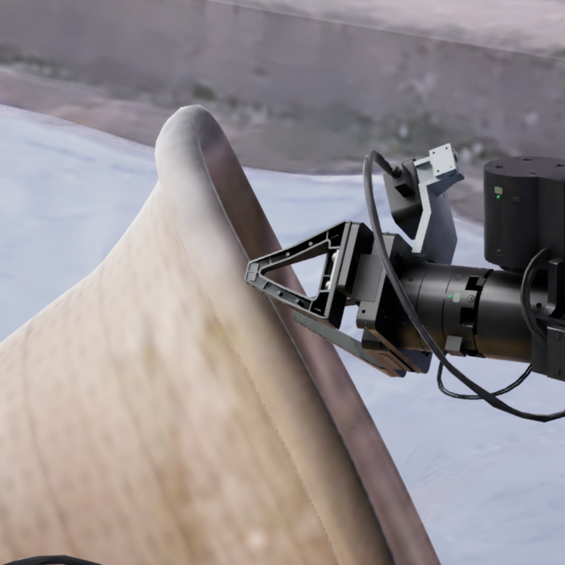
Give the depth of the surface at (201, 388) relative to the camera.
approx. 149 cm

What is the true 3D distance from the surface at (40, 465) to the surface at (201, 388)?
approx. 13 cm

Depth to the surface at (40, 465), please.
approx. 153 cm

i need the depth for the surface at (199, 216)
approx. 148 cm

Quick one: depth of the surface at (76, 349)?
approx. 156 cm

Need depth of the surface at (413, 513) from the camera.
approx. 188 cm

Using depth, how far is the surface at (199, 216) from the surface at (68, 455)?
approx. 19 cm

